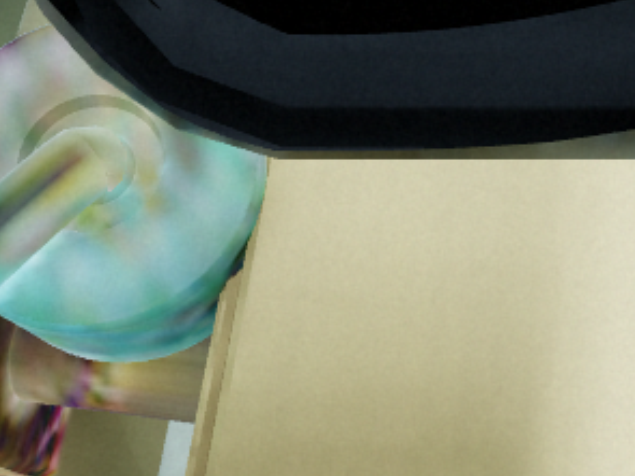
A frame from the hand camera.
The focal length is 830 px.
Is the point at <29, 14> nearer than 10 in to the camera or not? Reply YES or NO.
NO

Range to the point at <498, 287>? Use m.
~0.11 m

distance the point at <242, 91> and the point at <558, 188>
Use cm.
~10 cm

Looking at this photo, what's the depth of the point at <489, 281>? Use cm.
~11 cm

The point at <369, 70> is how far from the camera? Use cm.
~2 cm

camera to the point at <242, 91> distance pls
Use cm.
~2 cm

